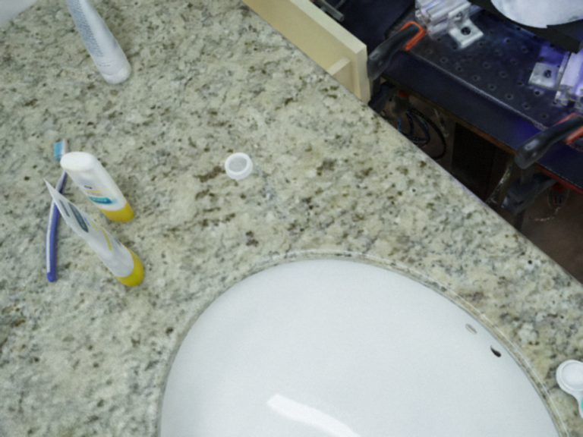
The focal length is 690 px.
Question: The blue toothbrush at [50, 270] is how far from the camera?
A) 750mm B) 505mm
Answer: A

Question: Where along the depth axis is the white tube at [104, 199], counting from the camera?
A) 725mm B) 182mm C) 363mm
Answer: A

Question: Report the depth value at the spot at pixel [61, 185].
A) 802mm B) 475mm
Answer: A

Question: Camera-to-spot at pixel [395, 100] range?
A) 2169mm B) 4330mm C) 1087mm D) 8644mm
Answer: C

